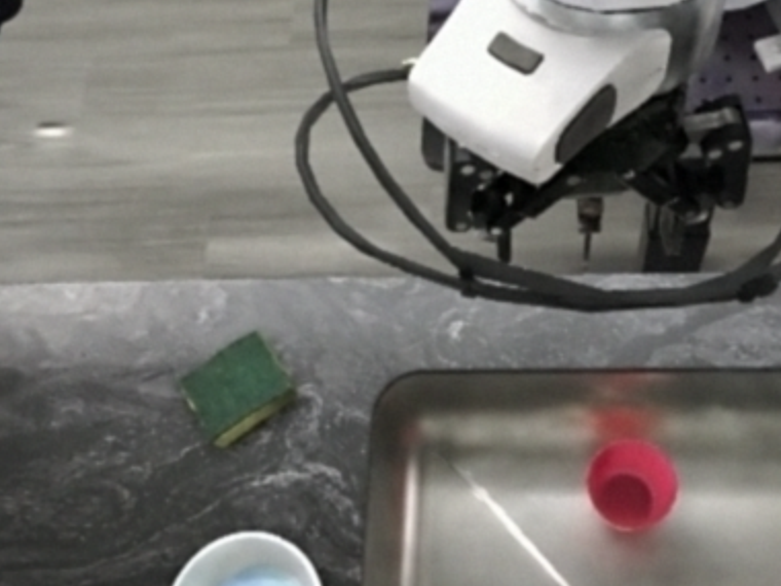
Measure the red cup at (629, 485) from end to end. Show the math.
Actual span: about 8.4 cm
Edges: (587, 485), (677, 485)
Span in pixels = 677 - 587 = 90 px
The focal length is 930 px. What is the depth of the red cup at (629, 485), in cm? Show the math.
Depth = focal length * actual span / span in pixels = 930 * 8.4 / 90 = 86.8 cm
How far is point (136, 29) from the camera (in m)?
2.127
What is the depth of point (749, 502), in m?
0.865
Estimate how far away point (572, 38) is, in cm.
32.7
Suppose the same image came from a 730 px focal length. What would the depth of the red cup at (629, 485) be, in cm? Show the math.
Depth = focal length * actual span / span in pixels = 730 * 8.4 / 90 = 68.1 cm
